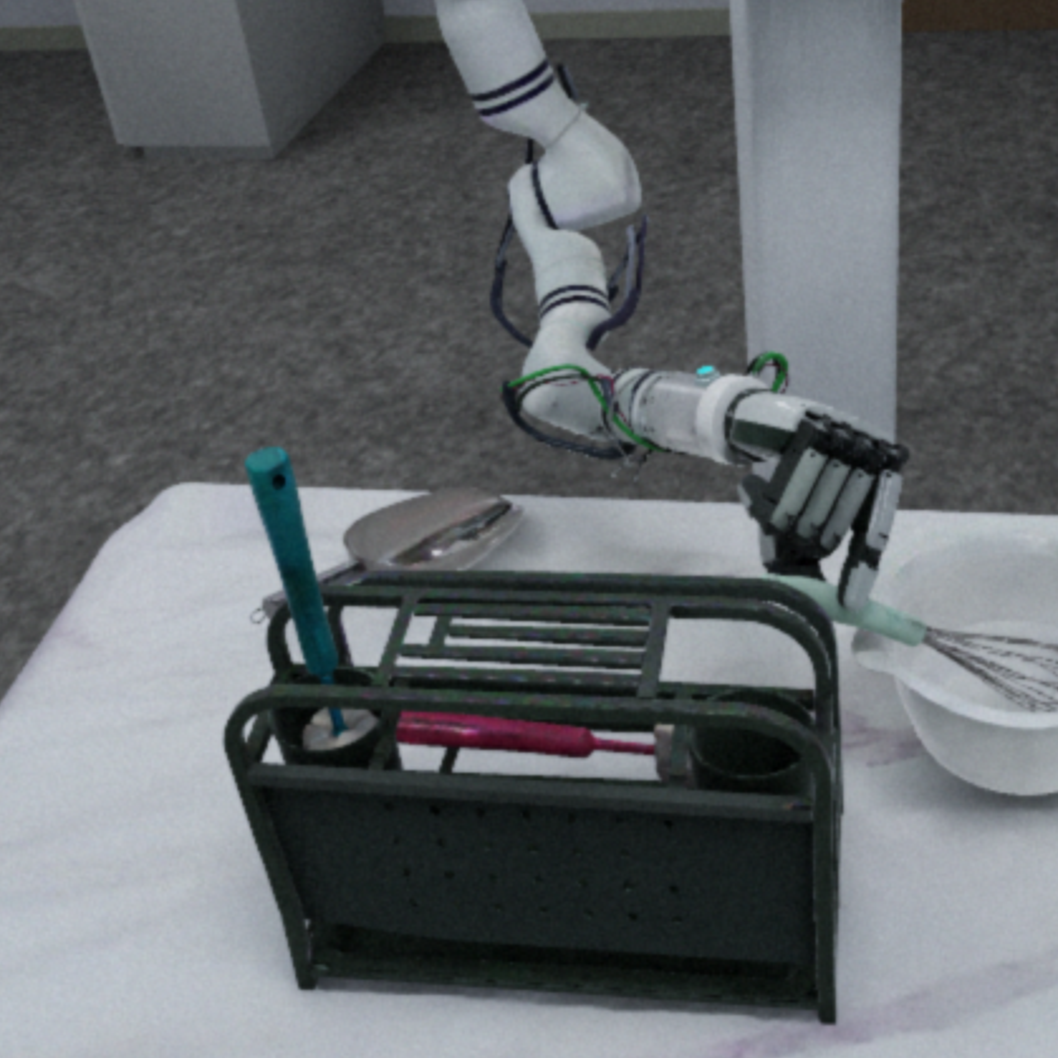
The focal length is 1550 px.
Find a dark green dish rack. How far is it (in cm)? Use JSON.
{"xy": [763, 879], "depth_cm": 89.0}
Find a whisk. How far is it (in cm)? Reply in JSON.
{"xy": [900, 619], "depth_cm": 101.4}
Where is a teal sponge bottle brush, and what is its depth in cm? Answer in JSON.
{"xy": [286, 508], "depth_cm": 83.5}
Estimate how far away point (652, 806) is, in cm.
85.5
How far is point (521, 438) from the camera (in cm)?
279.9
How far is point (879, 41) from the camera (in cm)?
138.1
